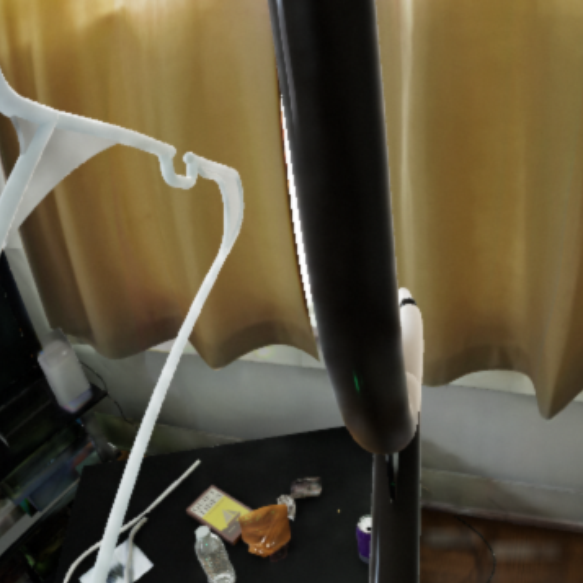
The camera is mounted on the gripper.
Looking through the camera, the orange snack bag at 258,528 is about 1.24 meters away.
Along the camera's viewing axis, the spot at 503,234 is 1.15 meters out.
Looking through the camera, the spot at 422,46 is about 0.97 meters away.
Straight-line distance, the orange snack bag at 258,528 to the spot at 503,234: 0.87 meters.
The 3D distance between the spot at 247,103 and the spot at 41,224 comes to 0.78 meters.
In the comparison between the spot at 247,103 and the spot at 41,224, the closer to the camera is the spot at 247,103.
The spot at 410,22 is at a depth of 0.98 meters.
